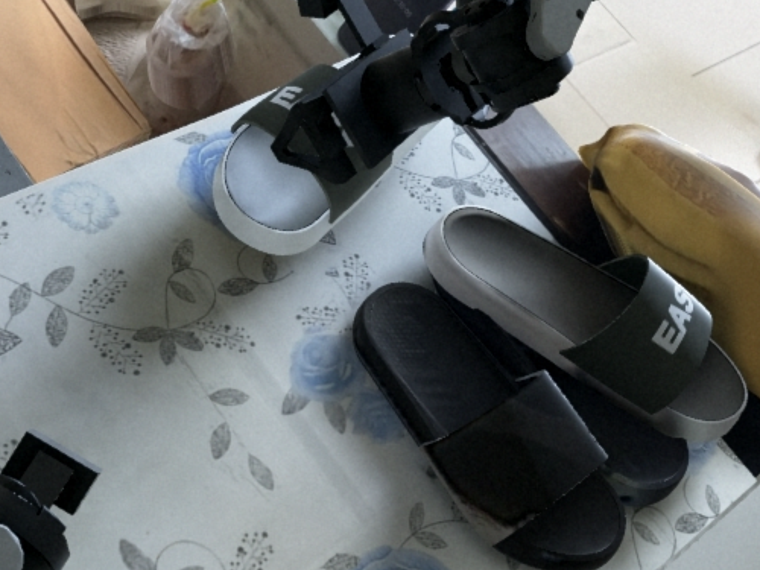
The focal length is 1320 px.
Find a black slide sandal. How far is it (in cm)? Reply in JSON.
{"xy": [516, 478], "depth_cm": 92.5}
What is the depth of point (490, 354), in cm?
102.6
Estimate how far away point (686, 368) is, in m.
1.02
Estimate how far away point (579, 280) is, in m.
1.09
